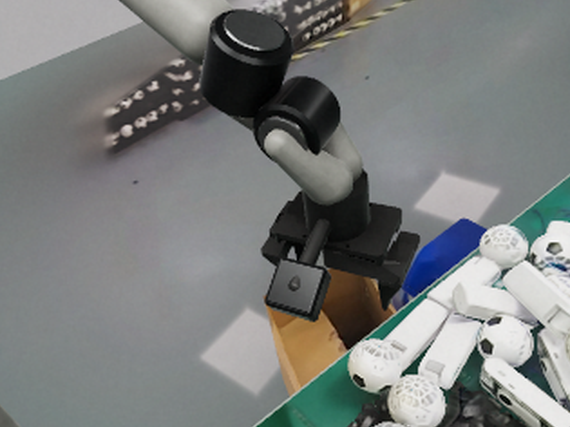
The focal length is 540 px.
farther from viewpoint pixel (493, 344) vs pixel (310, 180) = Pixel (493, 344).
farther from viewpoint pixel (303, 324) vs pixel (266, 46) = Pixel (303, 324).
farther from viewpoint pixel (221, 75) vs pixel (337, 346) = Pixel (337, 346).
